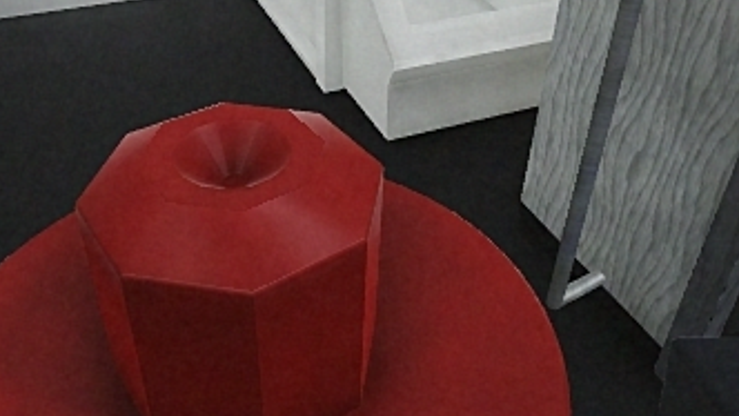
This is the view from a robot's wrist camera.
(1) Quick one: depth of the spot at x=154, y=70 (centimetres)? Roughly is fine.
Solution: 39 cm.
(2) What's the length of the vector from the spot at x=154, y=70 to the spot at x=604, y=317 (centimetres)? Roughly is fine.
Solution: 26 cm.
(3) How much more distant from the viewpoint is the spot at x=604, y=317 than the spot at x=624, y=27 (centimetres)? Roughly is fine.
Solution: 15 cm.
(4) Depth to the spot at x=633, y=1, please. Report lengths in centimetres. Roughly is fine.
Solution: 12 cm.
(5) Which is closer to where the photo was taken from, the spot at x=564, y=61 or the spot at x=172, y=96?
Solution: The spot at x=564, y=61.
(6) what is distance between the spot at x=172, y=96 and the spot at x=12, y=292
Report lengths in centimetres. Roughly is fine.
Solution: 31 cm.
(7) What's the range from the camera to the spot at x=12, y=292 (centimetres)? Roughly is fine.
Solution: 7 cm.
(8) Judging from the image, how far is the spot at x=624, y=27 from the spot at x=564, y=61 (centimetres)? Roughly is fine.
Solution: 14 cm.
